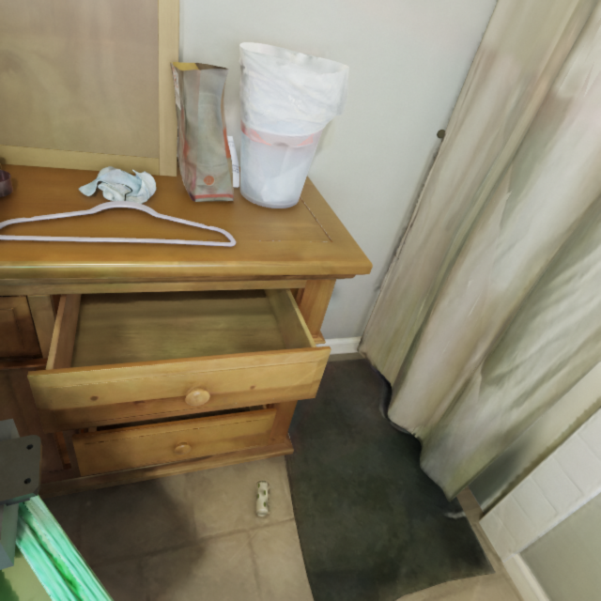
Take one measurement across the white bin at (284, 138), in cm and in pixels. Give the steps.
Real size ≈ 37.0 cm
Edge pixels: (288, 207), (294, 50)
Size in pixels = √((294 - 288)² + (207 - 50)²) = 157 px
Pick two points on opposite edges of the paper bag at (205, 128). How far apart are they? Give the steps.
Real size ≈ 29.8 cm
Edge pixels: (200, 63), (211, 200)
Size in pixels = √((211 - 200)² + (200 - 63)²) = 137 px
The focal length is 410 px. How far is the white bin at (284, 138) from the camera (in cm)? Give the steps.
Depth = focal length · real size / size in pixels = 410 · 37.0 / 157 = 96.6 cm
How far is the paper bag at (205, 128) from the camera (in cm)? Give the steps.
Depth = focal length · real size / size in pixels = 410 · 29.8 / 137 = 89.2 cm
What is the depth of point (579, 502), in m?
1.083
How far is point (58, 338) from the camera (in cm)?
73.8
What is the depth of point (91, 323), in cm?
94.7
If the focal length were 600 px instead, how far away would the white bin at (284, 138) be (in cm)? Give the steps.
Depth = focal length · real size / size in pixels = 600 · 37.0 / 157 = 141.4 cm
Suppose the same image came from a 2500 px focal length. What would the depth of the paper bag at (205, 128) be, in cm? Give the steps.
Depth = focal length · real size / size in pixels = 2500 · 29.8 / 137 = 543.8 cm
